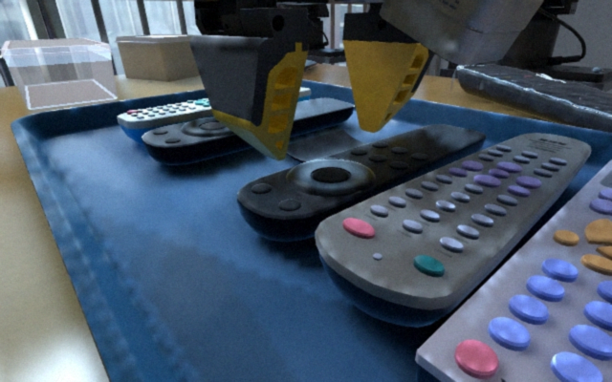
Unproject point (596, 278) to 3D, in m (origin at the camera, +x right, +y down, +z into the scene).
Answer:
(0.072, 0.022, 0.088)

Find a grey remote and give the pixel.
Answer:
[502, 188]

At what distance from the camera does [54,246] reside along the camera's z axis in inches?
5.58

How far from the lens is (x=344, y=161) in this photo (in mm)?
163

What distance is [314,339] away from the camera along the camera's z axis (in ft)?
0.314

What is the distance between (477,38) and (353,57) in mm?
131

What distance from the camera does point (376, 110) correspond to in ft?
0.768

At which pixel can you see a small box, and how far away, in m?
(175, 59), 0.500 m

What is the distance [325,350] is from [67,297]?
0.283 ft

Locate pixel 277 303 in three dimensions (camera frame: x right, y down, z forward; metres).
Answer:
(-0.009, 0.034, 0.108)

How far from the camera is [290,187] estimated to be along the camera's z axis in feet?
0.467

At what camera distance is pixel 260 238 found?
14.0 cm

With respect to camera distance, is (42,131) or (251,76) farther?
(42,131)

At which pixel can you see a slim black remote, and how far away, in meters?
[176, 140], 0.198 meters

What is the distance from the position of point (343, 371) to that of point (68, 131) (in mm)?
281

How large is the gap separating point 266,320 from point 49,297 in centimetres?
7.4

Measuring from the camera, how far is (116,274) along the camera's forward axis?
0.385 ft

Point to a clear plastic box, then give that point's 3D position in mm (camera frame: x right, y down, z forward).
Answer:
(65, 82), at (-247, -111, 364)

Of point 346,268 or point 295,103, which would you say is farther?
point 295,103

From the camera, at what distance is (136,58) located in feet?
1.670

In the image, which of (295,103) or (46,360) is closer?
(46,360)
